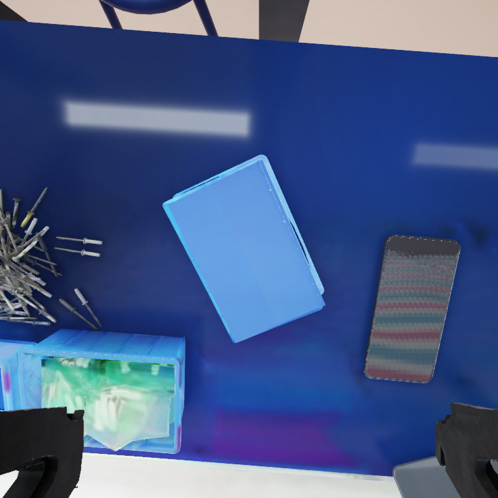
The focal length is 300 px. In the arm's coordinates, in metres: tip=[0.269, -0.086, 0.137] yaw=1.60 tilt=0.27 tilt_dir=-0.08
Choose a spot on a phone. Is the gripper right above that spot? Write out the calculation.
Phone: at (409, 343)
Going straight down, the gripper lands at: (259, 267)
Error right in the image ≈ 0.151 m
Error up in the image ≈ -0.085 m
Image right, in the arm's axes = (cos(yaw), sin(yaw)) = (cos(1.60), sin(1.60)) = (-0.029, 1.000)
Image up, in the arm's axes = (-sin(yaw), cos(yaw)) = (-1.000, -0.029)
Move = error right · image right + error up · image up = 0.151 · (-0.029, 1.000) + (-0.085) · (-1.000, -0.029) = (0.081, 0.153) m
Goal = tip + move = (0.269, -0.086) + (0.081, 0.153) = (0.350, 0.067) m
Distance to move = √(0.081² + 0.153²) = 0.173 m
Lined up (within 0.02 m)? 0.173 ≥ 0.02, so no
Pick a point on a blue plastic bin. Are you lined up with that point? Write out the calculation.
Blue plastic bin: at (237, 235)
Going straight down, the gripper lands at: (259, 267)
Error right in the image ≈ -0.018 m
Error up in the image ≈ 0.027 m
Image right, in the arm's axes = (cos(yaw), sin(yaw)) = (cos(1.60), sin(1.60)) = (-0.029, 1.000)
Image up, in the arm's axes = (-sin(yaw), cos(yaw)) = (-1.000, -0.029)
Move = error right · image right + error up · image up = -0.018 · (-0.029, 1.000) + 0.027 · (-1.000, -0.029) = (-0.026, -0.019) m
Goal = tip + move = (0.269, -0.086) + (-0.026, -0.019) = (0.243, -0.105) m
Distance to move = √((-0.026)² + (-0.019)²) = 0.032 m
Lined up (within 0.02 m)? 0.032 ≥ 0.02, so no
